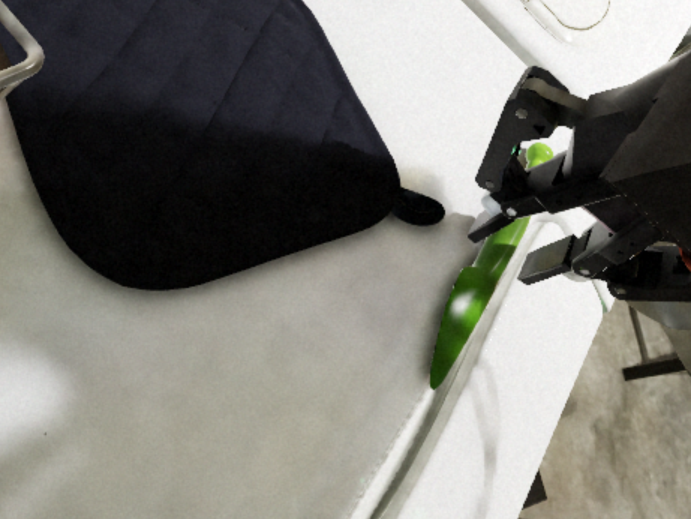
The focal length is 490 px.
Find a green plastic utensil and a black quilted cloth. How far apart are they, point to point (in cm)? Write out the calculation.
Green plastic utensil: at (492, 258), depth ≈ 27.8 cm
Black quilted cloth: at (159, 179), depth ≈ 22.6 cm
Difference across the image ≈ 17.2 cm
Depth difference = 27.8 - 22.6 = 5.2 cm
Distance = sqrt(difference across the image^2 + depth difference^2) = sqrt(17.2^2 + 5.2^2) = 18.0 cm
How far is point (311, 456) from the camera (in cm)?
21.1
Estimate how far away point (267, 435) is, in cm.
20.8
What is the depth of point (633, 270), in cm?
24.7
